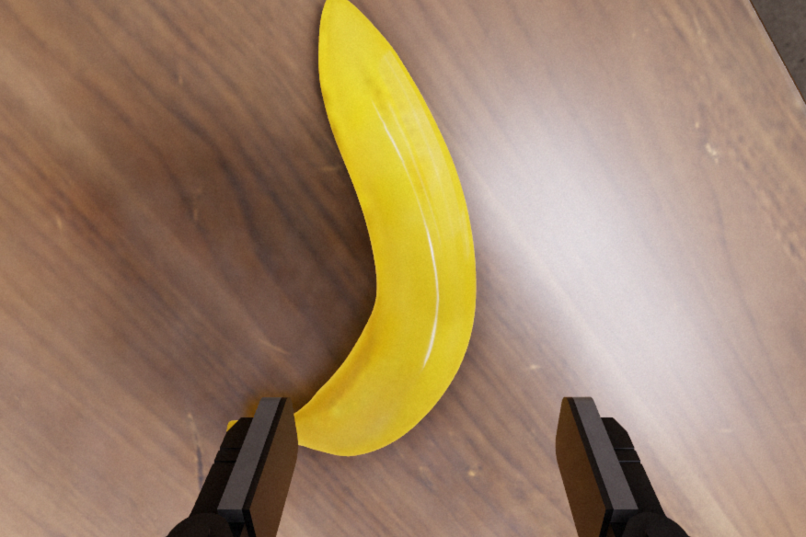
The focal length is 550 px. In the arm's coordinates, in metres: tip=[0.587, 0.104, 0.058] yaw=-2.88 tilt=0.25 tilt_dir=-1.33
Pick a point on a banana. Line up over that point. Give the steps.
Banana: at (393, 130)
Spot straight below the gripper: (425, 361)
Offset right in the image ≈ -0.011 m
Offset up in the image ≈ 0.076 m
Image right, in the arm's axes = (cos(yaw), sin(yaw)) = (cos(-2.88), sin(-2.88)) = (-0.966, -0.259)
Image up, in the arm's axes = (-sin(yaw), cos(yaw)) = (0.259, -0.966)
Move = offset right × image right + offset up × image up = -0.011 × (-0.966, -0.259) + 0.076 × (0.259, -0.966) = (0.030, -0.071) m
Goal = tip + move = (0.587, 0.104) + (0.030, -0.071) = (0.617, 0.033) m
Length of the move = √(0.030² + (-0.071)²) = 0.077 m
Lined up to begin with (within 0.02 m)? 0.077 ≥ 0.02, so no
